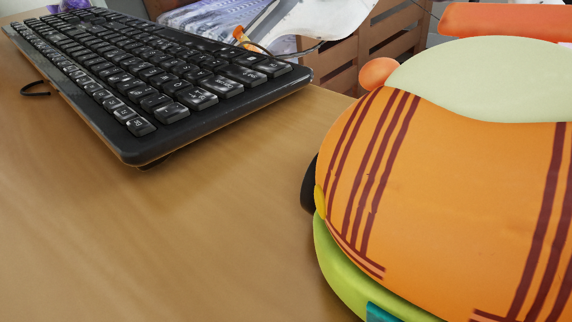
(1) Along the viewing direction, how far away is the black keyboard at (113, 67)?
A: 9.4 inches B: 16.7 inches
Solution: A
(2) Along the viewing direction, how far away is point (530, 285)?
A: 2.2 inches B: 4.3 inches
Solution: A
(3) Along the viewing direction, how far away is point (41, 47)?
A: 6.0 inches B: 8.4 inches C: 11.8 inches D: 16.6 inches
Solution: C
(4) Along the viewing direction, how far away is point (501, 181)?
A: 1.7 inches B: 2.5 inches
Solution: B
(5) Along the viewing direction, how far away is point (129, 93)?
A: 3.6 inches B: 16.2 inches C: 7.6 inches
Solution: C
